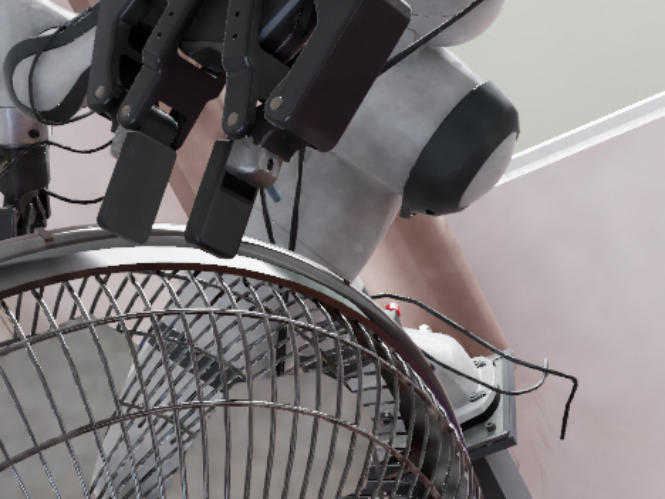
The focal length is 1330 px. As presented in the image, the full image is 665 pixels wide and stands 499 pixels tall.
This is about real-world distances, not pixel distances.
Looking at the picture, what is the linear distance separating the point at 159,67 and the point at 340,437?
0.307m

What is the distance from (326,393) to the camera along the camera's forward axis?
70.5 cm

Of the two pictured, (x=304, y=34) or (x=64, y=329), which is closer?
(x=304, y=34)

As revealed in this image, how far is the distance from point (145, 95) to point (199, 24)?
3.3 cm

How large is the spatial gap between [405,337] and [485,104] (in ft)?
0.809

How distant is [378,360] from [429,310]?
1003mm

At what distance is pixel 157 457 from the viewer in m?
0.577

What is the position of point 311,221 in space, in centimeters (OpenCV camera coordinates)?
(-1.6, -2.1, 100.8)

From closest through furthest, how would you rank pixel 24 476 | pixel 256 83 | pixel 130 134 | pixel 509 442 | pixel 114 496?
pixel 256 83 → pixel 130 134 → pixel 114 496 → pixel 24 476 → pixel 509 442

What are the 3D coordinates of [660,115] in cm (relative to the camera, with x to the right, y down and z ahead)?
(53.0, -21.6, 215.6)

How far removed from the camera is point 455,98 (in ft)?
3.032

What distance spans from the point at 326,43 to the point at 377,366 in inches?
10.29

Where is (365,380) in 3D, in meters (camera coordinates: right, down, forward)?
(0.040, 0.155, 1.587)

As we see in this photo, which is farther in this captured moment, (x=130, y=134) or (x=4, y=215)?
(x=4, y=215)

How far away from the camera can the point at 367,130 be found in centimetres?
93.4

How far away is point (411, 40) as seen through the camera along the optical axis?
2.965ft

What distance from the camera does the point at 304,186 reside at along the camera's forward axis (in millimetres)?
1010

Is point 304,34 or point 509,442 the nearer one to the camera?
point 304,34

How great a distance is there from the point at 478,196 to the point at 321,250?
13.2cm

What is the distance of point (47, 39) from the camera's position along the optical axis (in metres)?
1.463

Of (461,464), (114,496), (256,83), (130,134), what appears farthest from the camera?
(461,464)

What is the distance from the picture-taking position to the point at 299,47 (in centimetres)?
48.1

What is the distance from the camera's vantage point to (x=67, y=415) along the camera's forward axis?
25.80 inches
